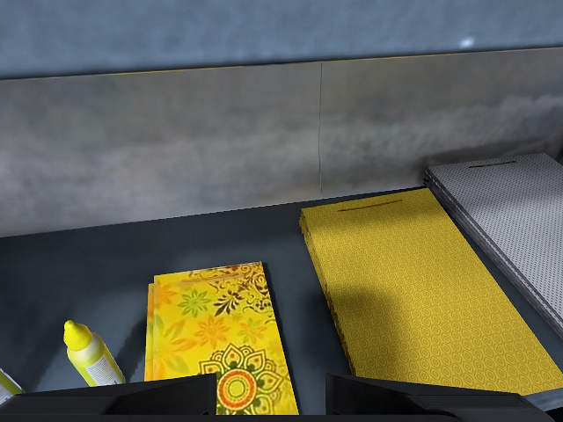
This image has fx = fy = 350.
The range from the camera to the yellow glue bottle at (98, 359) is 31.4 cm.
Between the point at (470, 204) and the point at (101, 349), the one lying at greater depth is the point at (470, 204).
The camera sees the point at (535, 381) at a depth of 35.9 cm.
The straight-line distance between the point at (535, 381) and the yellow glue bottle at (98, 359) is 42.9 cm.
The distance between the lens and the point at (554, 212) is 56.5 cm.
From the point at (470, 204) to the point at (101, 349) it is 55.7 cm.
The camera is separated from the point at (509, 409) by 5.0 cm.
